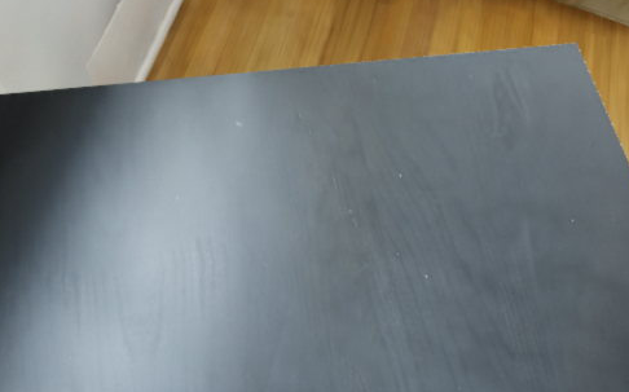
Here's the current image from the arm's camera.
Q: From the camera, how far is the point at (196, 247)?
A: 379 millimeters
Q: What distance separates the point at (317, 150) from the camera?
A: 432 millimeters
Q: Give the depth of the point at (241, 286) relative to the camera.
A: 369 millimeters
Q: How much farther off is the point at (492, 239) than the point at (12, 369)?
A: 91 millimeters
Q: Estimate the camera's range to the point at (429, 361).
A: 361 millimeters
Q: Could you estimate how far the point at (546, 263) is from the camera?
A: 408 millimeters
